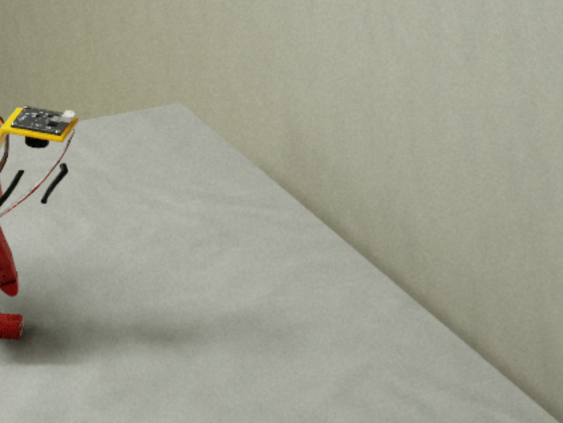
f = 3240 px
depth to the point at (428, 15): 2.14 metres
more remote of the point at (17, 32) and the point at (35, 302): the point at (17, 32)
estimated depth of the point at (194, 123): 2.31 metres
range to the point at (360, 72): 2.24 metres
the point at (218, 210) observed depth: 2.18 metres
